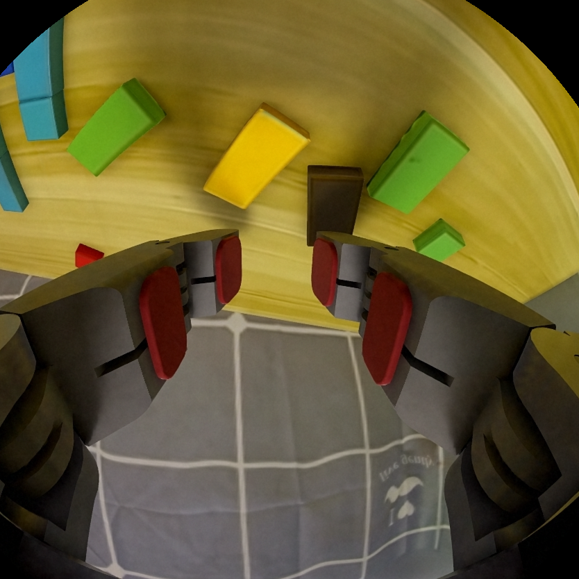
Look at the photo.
Q: What distance is the long green block at pixel x=420, y=146 from the camera at?
A: 4 inches
Q: Give me the depth of the surface at x=107, y=152.
A: 4 inches
Q: Assess if the small light blue cube at pixel x=57, y=132 is at a larger distance from the camera than the light blue block at pixel x=14, y=204. Yes or no?
A: no
Q: What is the Euclidean distance between the small light blue cube at pixel x=57, y=132 and the yellow block at pixel x=239, y=169?
A: 4 inches
Q: Which would the camera see as farther away: the small green block at pixel x=446, y=239 or the yellow block at pixel x=239, y=169?
A: the small green block
Q: Between the surface at x=521, y=397 and the dark brown block at pixel x=332, y=194, which is at greater depth?
A: the dark brown block at pixel x=332, y=194
Q: For the surface at x=461, y=464 and the surface at x=446, y=156, which is farther from the camera?
A: the surface at x=446, y=156
